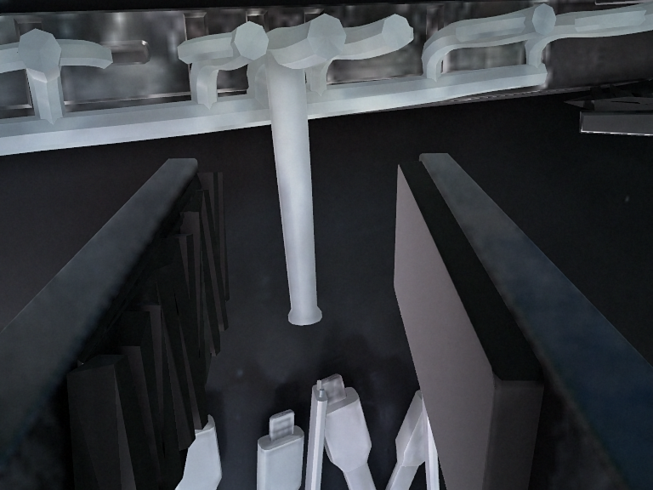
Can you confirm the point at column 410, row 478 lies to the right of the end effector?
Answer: yes
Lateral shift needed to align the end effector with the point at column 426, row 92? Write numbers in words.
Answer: two centimetres to the right
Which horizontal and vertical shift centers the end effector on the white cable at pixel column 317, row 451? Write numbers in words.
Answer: zero centimetres to the right, seven centimetres down
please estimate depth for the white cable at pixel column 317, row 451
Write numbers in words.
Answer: fourteen centimetres
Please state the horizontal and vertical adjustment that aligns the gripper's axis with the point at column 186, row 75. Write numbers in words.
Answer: two centimetres to the left, two centimetres up
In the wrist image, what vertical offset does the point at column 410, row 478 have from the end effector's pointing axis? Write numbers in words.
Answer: nine centimetres down
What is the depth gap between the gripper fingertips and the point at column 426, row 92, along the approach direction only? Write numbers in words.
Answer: three centimetres
